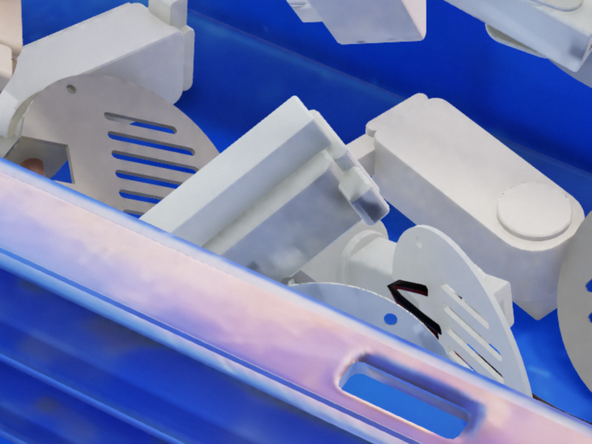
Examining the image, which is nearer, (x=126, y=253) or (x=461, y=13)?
(x=126, y=253)

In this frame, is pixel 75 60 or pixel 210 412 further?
pixel 75 60

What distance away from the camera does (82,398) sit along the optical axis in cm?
35.6

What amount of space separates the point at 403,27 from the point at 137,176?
17.5 centimetres

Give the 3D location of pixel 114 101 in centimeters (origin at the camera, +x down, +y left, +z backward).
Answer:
(-3.6, 5.4, -64.4)

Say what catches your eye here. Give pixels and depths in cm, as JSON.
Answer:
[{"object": "slotted disc bracket", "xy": [87, 152], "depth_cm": 62.6}]

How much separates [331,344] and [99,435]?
0.063 meters

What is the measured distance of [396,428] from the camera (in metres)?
0.320

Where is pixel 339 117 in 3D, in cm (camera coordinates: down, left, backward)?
(-3.3, -1.4, -67.9)

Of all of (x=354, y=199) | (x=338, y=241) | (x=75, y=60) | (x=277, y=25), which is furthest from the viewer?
(x=277, y=25)

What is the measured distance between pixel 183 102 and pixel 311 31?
47 millimetres

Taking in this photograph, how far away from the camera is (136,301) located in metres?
0.336

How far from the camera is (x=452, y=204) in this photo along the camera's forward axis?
61.2 cm

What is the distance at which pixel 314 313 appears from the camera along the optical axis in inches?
13.20

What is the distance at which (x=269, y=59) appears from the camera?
698 millimetres

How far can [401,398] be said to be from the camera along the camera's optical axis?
1.116 ft

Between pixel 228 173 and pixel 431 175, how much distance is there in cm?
8.7

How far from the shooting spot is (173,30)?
66.5 centimetres
